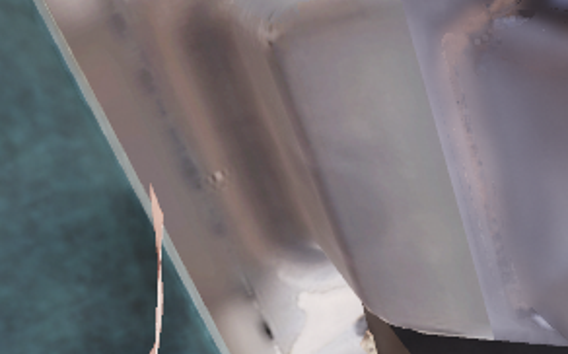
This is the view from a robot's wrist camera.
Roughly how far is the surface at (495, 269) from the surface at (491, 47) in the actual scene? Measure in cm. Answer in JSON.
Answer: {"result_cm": 14.9}
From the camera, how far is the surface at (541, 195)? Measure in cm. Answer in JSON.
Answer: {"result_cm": 31.8}
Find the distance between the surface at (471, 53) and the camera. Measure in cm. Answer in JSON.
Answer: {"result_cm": 31.5}
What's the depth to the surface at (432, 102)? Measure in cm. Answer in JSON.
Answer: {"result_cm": 34.8}
